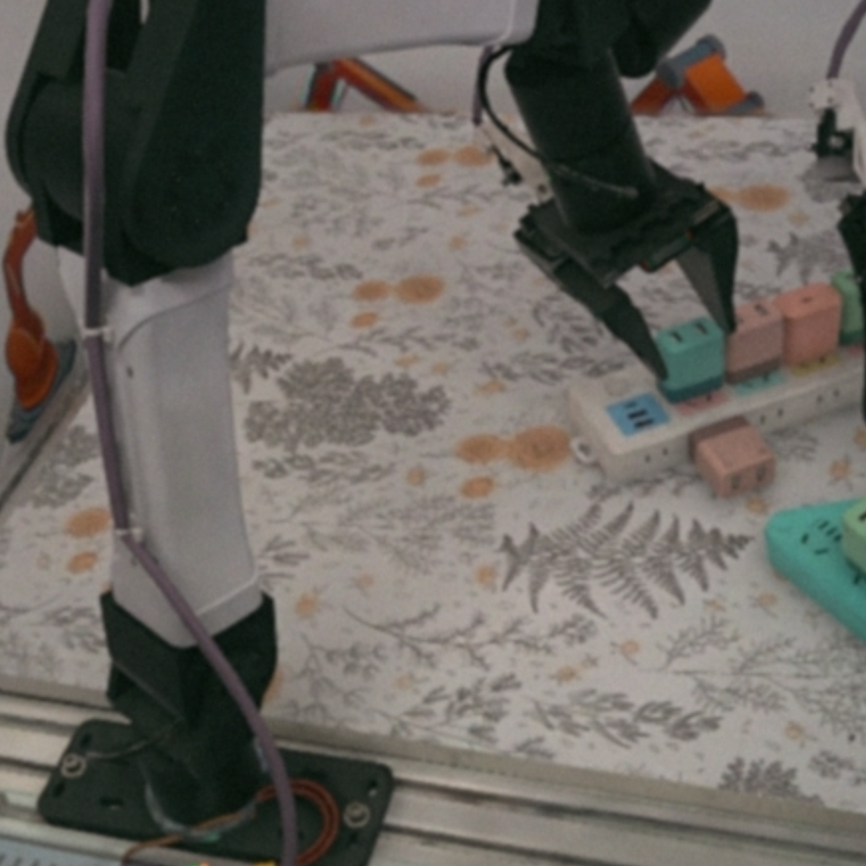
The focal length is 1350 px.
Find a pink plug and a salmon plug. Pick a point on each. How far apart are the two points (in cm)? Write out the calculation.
Pink plug: pixel (718, 453), depth: about 86.8 cm
Salmon plug: pixel (809, 316), depth: about 88.7 cm
Difference across the image: about 11.1 cm
Depth difference = 88.7 - 86.8 = 1.9 cm
Distance = sqrt(difference across the image^2 + depth difference^2) = sqrt(11.1^2 + 1.9^2) = 11.3 cm
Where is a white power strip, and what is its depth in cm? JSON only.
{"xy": [604, 426], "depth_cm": 90.2}
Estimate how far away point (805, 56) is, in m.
1.185
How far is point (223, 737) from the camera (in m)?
0.689
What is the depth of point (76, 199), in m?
0.537
